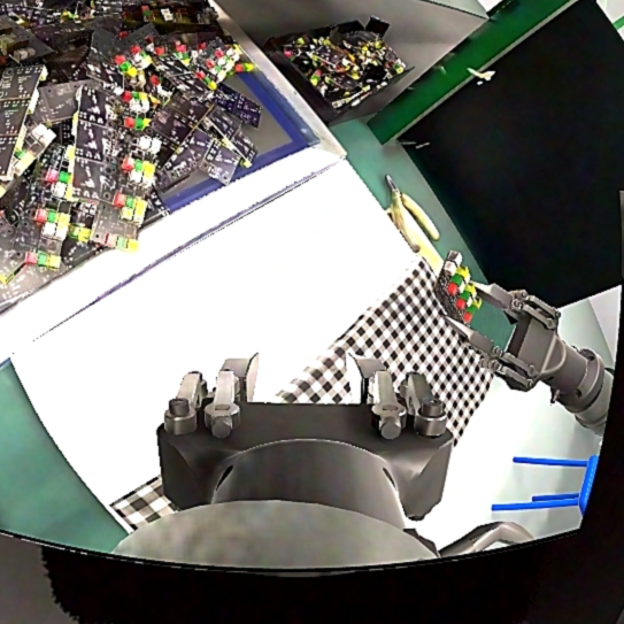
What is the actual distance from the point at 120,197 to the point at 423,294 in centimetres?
37.7

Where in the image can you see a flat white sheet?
(299, 277)

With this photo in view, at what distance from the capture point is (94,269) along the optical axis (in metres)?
0.30

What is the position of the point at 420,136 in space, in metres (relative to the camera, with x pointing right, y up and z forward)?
(0.176, 0.277, 0.633)

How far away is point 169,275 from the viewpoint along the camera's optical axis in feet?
1.15

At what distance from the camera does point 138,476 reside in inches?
11.38

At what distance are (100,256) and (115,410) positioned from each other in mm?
121

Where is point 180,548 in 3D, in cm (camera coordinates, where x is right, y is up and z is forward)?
(-1.5, -2.9, 4.5)

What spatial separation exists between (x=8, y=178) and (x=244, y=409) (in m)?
0.26

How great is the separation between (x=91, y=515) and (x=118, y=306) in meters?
0.17

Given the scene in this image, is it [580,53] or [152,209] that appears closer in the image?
[152,209]

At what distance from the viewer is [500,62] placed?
1.622ft

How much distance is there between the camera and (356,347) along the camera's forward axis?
0.44m

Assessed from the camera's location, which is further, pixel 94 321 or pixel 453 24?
pixel 453 24

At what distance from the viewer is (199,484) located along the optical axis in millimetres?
110

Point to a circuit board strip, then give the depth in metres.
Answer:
(122, 209), 0.318 metres

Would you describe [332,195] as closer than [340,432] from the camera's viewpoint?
No

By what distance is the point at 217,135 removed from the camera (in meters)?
0.44

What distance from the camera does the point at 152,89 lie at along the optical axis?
386 millimetres
